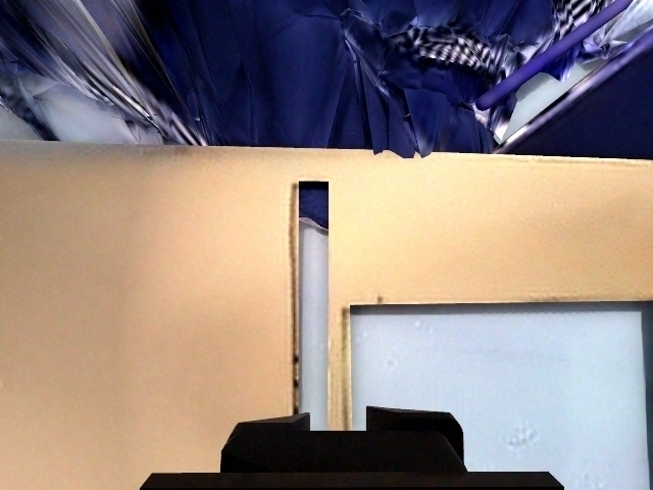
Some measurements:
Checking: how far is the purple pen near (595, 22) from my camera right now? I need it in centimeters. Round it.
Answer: 22 centimeters
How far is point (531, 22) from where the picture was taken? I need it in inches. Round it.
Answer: 9 inches
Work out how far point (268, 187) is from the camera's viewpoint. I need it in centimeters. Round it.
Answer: 21 centimeters
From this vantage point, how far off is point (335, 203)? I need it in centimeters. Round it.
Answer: 21 centimeters
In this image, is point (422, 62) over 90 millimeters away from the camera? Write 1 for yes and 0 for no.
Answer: 1
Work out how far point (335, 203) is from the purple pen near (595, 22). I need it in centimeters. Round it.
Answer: 20 centimeters
